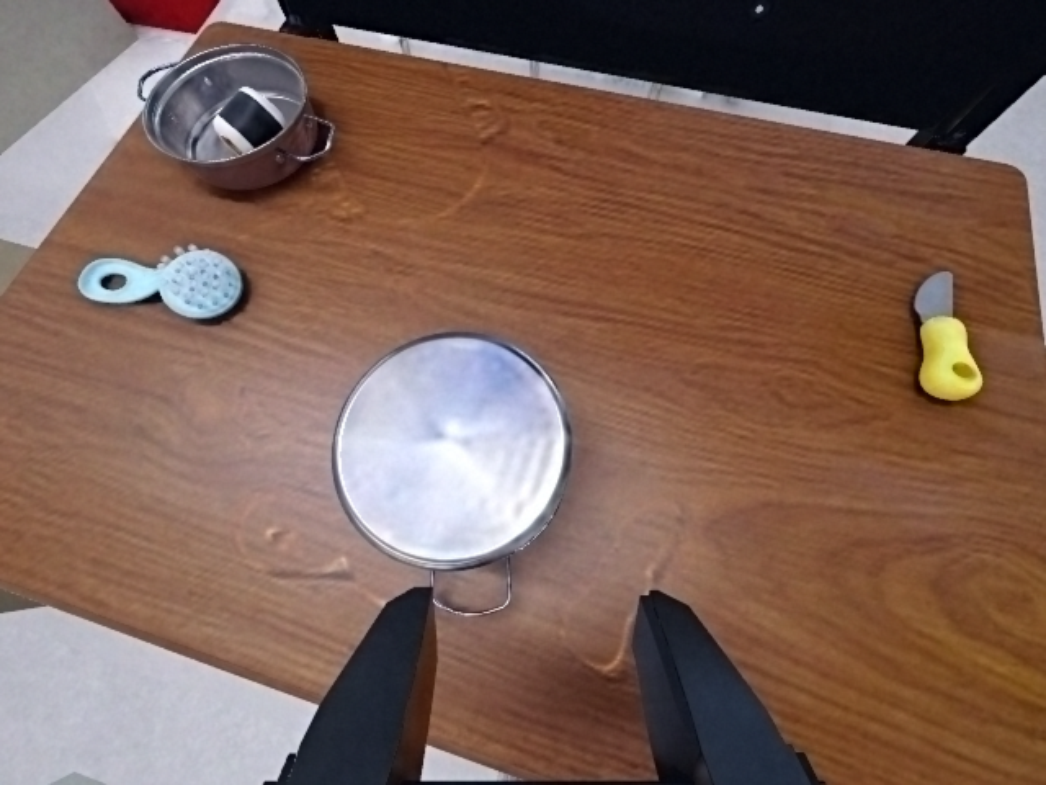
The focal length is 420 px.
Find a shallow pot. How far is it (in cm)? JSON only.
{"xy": [205, 76], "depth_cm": 28.3}
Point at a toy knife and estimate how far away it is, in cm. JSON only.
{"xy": [943, 367], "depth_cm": 21.2}
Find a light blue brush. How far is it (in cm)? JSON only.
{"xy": [211, 273], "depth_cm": 23.9}
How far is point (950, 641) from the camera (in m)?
0.189
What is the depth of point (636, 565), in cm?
20.2
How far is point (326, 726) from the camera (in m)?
0.075
